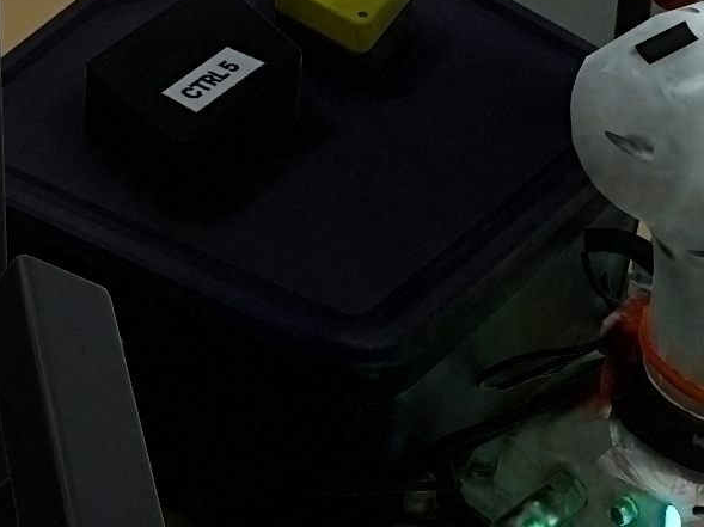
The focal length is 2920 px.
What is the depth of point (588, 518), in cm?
170.3
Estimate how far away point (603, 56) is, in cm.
150.1
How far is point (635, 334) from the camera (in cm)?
166.9
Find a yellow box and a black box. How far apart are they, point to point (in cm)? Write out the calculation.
Yellow box: pixel (356, 30), depth: about 179.8 cm
Black box: pixel (200, 80), depth: about 173.2 cm
Gap across the image: about 10.0 cm
Depth gap = 179.8 - 173.2 = 6.6 cm
Straight-line distance = sqrt(gap across the image^2 + depth gap^2) = sqrt(10.0^2 + 6.6^2) = 12.0 cm
